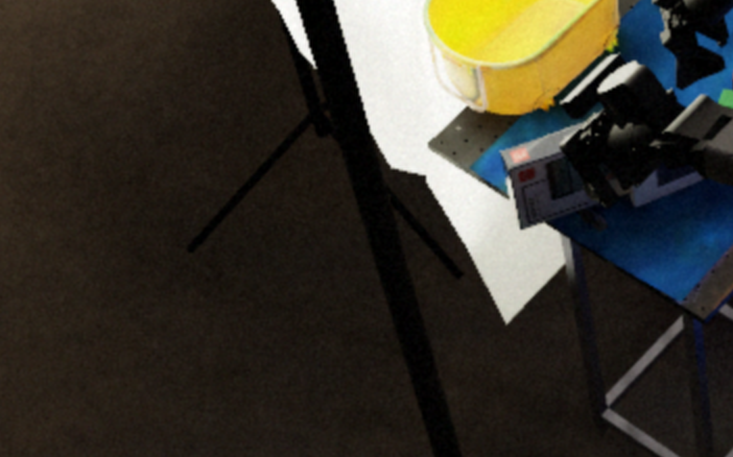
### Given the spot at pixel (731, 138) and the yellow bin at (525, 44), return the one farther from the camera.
The yellow bin at (525, 44)

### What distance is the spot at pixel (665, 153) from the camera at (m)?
2.39m

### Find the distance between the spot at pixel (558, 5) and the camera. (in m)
3.10m

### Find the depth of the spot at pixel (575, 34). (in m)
2.92m

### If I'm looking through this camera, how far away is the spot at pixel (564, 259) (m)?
3.15m

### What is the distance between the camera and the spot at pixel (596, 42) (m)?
2.97m

